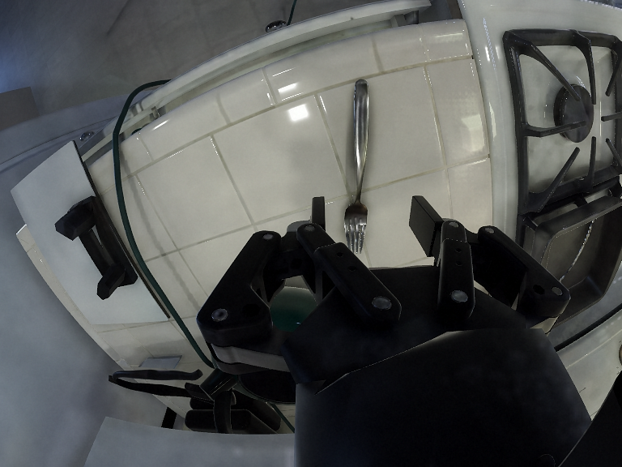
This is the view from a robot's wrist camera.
> Check which of the spot at pixel (x=594, y=314) and the burner grate at (x=534, y=36) is farther from the camera.
the spot at pixel (x=594, y=314)
> the white panel at (x=95, y=274) further from lens than the spot at pixel (x=332, y=64)
yes
> Can you tell how far the silver fork at (x=354, y=215) is from the camera (centimetres)?
30cm
> So how far is the burner grate at (x=534, y=36) from the spot at pixel (x=604, y=306) (centimetres)?
57cm
> In three-dimensional space, how far apart are the silver fork at (x=354, y=215) and the white panel at (x=95, y=274) (centimetres)?
39cm
> Does the spot at pixel (x=344, y=301) fall at a range of less than 18cm from the camera?
yes
> Compare the spot at pixel (x=206, y=370) with the spot at pixel (x=130, y=43): which one is closer to the camera?
the spot at pixel (x=206, y=370)
